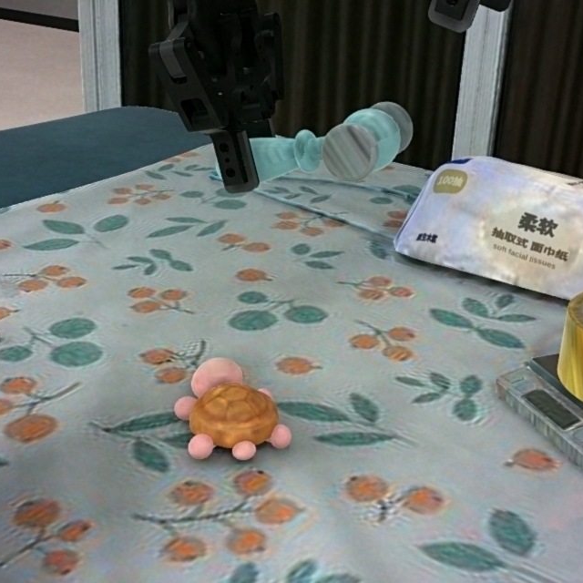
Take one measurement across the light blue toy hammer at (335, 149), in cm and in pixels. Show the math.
Actual size ≈ 10.1 cm
Endpoints: (256, 172), (412, 129)
Size in pixels = √((412 - 256)² + (172 - 129)²) = 162 px
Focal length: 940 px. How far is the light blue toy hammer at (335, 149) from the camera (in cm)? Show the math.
Depth = focal length × actual size / size in pixels = 940 × 10.1 / 162 = 58.6 cm
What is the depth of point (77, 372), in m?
0.587
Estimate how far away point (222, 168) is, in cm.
58.3
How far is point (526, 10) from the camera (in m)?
1.120
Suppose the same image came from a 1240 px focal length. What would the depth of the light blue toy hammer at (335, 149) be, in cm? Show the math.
Depth = focal length × actual size / size in pixels = 1240 × 10.1 / 162 = 77.3 cm
